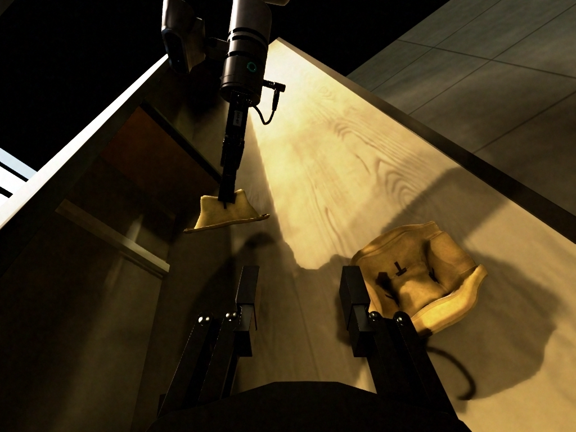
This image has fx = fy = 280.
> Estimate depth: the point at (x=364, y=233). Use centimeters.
The point at (x=364, y=233) sits about 39.5 centimeters away.
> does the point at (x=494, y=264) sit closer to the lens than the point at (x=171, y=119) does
yes
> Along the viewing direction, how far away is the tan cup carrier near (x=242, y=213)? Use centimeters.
It's 34.5 centimeters away.
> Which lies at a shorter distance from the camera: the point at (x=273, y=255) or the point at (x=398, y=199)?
The nearer one is the point at (x=398, y=199).
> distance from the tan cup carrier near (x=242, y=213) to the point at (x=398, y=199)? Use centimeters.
About 22.0 centimeters.
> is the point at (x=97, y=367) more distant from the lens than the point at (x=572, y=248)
yes
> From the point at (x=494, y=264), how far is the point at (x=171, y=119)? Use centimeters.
About 123.8 centimeters.
